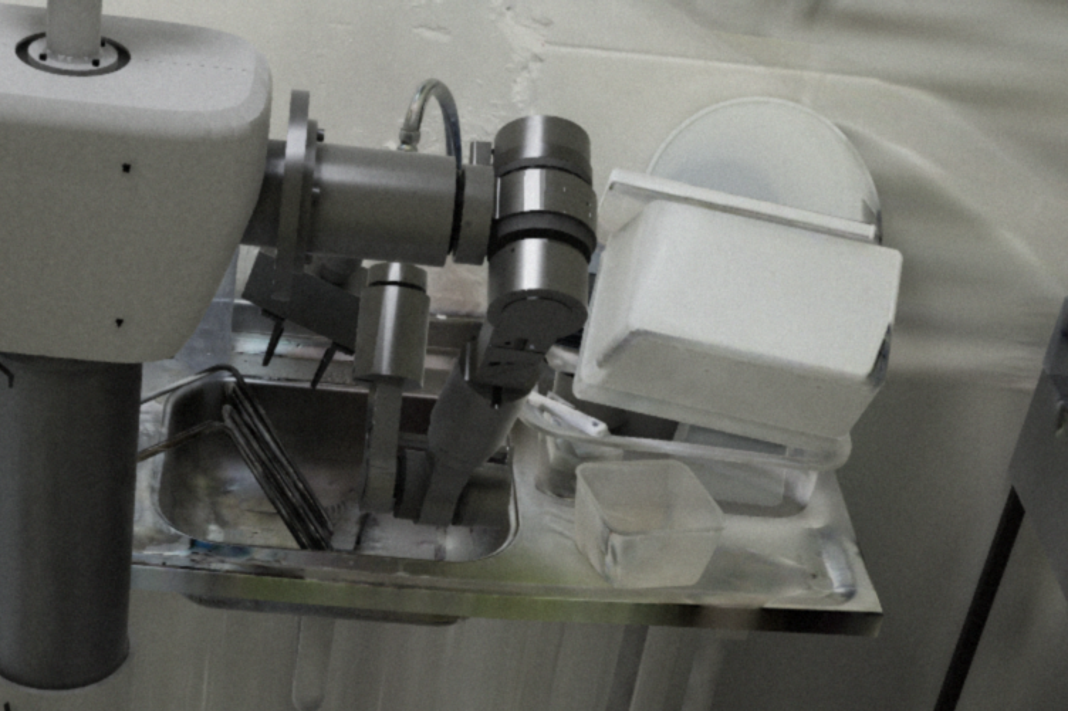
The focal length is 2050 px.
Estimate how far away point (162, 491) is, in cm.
231.4
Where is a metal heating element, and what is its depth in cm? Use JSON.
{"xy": [283, 469], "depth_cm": 238.0}
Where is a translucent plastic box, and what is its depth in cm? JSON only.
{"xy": [632, 542], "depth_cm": 214.5}
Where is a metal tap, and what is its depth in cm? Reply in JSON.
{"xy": [449, 105], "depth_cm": 232.9}
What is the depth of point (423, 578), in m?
2.185
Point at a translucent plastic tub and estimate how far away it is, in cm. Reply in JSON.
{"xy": [716, 419], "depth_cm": 229.0}
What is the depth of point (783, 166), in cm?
240.8
